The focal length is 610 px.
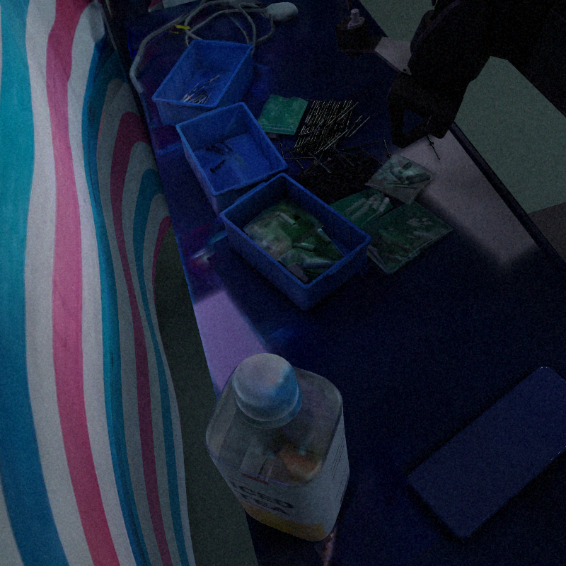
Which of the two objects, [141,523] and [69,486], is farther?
[141,523]

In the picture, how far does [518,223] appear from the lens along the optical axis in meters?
0.672

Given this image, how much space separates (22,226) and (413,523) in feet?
1.364

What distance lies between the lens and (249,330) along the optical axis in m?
0.619

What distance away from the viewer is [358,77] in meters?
0.859

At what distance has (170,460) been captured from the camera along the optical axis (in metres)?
0.960

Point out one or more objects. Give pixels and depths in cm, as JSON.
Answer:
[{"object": "filled packet", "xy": [315, 252], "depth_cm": 64.3}, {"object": "phone", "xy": [461, 475], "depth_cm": 50.3}, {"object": "green bag", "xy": [399, 181], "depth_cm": 71.0}, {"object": "blue bin", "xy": [352, 247], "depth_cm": 65.8}]

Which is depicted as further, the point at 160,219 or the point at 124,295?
the point at 160,219

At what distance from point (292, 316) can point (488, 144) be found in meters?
1.419

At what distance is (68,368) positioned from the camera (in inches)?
22.66

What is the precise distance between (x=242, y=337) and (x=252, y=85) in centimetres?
42.1

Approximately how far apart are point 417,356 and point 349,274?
0.112m

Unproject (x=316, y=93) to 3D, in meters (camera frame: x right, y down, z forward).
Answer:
(0.046, -0.262, 0.847)

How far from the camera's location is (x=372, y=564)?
47.7 centimetres

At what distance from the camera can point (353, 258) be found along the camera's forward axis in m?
0.605

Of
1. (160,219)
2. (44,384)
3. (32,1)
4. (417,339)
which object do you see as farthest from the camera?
(160,219)

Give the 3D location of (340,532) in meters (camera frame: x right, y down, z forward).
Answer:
(0.046, 0.201, 0.493)

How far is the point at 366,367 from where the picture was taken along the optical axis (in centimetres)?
58.2
